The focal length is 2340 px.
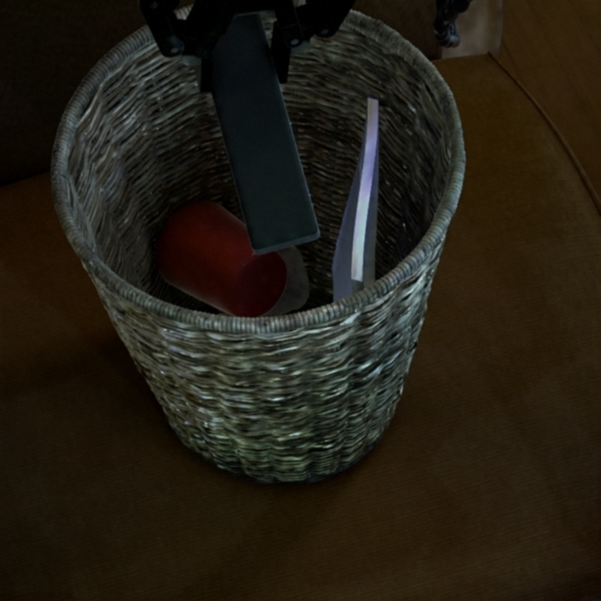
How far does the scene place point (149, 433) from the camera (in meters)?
1.751

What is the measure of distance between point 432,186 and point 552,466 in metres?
0.249

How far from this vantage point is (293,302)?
1.758m

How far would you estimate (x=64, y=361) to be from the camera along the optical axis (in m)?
1.797

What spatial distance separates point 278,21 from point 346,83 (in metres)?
0.279

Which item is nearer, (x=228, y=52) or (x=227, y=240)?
(x=228, y=52)

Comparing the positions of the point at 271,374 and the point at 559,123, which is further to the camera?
the point at 559,123

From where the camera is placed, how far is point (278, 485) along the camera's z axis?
172.2 centimetres

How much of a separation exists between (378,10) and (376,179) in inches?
17.17

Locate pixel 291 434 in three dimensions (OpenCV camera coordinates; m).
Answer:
(-0.006, 0.094, 1.634)

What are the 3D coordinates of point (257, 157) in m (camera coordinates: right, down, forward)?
(-0.026, -0.087, 1.423)

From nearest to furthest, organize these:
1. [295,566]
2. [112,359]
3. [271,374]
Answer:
[271,374] < [295,566] < [112,359]

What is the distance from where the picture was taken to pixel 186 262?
1.706m

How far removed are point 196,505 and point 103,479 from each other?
0.239ft

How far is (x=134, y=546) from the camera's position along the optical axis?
1.691 metres

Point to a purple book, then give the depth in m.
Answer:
(362, 221), 1.527 m

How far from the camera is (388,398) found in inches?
66.12

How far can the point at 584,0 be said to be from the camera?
2.738 m

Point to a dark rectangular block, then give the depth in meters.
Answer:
(281, 192), 1.416 meters
